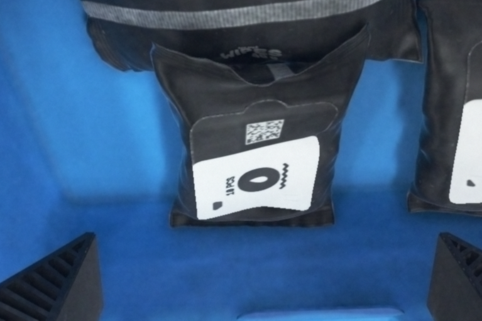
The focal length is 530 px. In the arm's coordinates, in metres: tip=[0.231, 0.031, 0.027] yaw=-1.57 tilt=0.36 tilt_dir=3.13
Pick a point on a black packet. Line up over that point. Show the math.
Black packet: pixel (281, 175)
Going straight down, the gripper lands at: (258, 146)
Error right in the picture: about 0.012 m
Error up in the picture: about -0.030 m
Picture right, in the arm's axes = (cos(yaw), sin(yaw)) = (cos(-1.57), sin(-1.57)) = (0.001, -1.000)
Picture up, in the arm's axes = (-sin(yaw), cos(yaw)) = (1.000, 0.001)
Move = error right * picture right + error up * picture up = 0.012 * (0.001, -1.000) + (-0.030) * (1.000, 0.001) = (-0.030, -0.012) m
New position = tip + move = (0.231, 0.031) + (-0.030, -0.012) = (0.201, 0.019) m
Distance to move = sqrt((-0.030)^2 + (-0.012)^2) = 0.032 m
Lined up already (within 0.02 m)? 0.032 >= 0.02, so no
